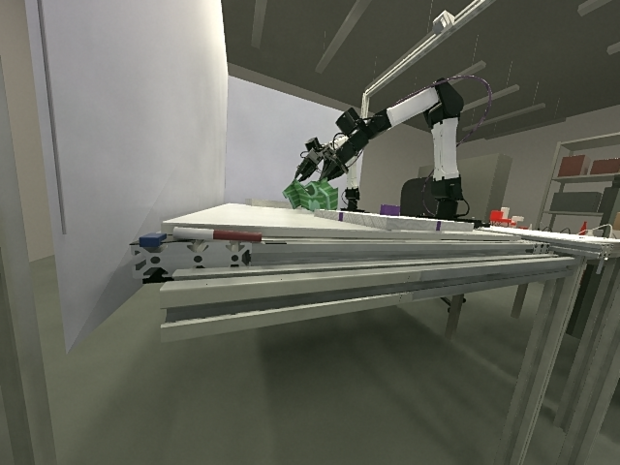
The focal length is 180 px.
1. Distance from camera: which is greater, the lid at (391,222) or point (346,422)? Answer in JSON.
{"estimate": "point (346,422)"}
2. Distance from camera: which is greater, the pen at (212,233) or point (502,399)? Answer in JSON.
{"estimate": "point (502,399)"}
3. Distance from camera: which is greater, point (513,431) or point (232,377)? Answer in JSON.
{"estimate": "point (232,377)"}
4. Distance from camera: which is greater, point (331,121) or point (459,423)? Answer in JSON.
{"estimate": "point (331,121)"}
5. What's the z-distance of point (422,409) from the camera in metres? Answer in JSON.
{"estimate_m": 0.752}
